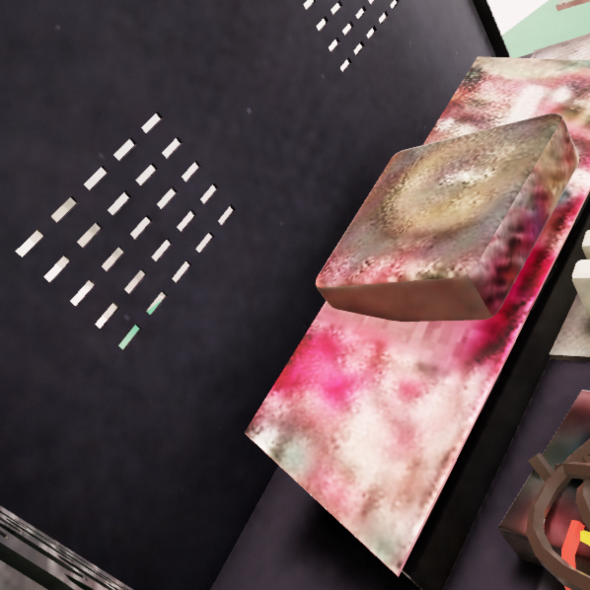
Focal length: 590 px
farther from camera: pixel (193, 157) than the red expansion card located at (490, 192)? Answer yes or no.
yes
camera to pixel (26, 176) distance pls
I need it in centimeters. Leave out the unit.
12.8
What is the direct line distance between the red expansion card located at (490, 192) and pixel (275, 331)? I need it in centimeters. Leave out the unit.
7.5
